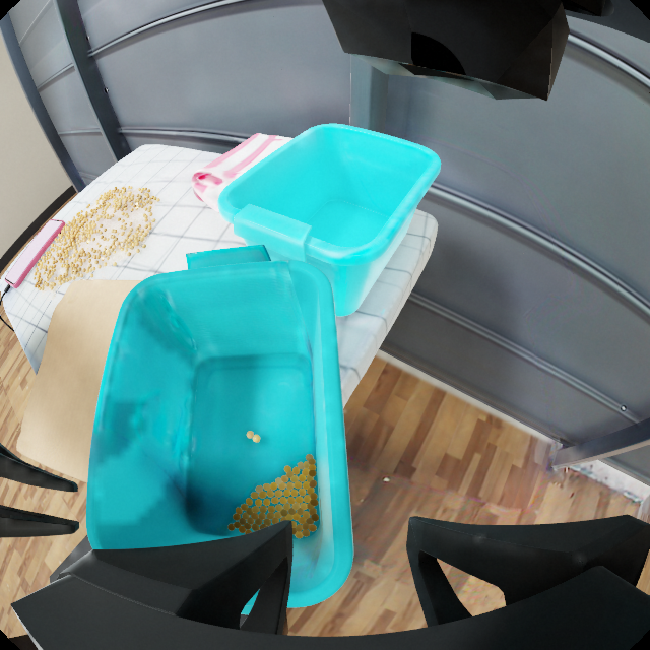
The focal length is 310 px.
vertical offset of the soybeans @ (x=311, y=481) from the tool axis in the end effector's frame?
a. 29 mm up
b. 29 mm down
b
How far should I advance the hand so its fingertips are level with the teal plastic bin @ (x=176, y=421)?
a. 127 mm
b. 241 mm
a
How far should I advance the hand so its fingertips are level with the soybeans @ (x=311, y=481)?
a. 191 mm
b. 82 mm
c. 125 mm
c
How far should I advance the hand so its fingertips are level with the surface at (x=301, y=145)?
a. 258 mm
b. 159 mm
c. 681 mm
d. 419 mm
b
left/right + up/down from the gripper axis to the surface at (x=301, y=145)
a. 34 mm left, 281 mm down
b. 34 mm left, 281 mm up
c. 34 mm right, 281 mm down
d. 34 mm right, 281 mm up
b
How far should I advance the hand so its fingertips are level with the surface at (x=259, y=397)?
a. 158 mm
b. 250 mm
a
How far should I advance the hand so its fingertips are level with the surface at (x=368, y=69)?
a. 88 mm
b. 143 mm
b
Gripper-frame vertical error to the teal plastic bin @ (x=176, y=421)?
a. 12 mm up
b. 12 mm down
a
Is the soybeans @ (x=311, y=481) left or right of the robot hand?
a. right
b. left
b
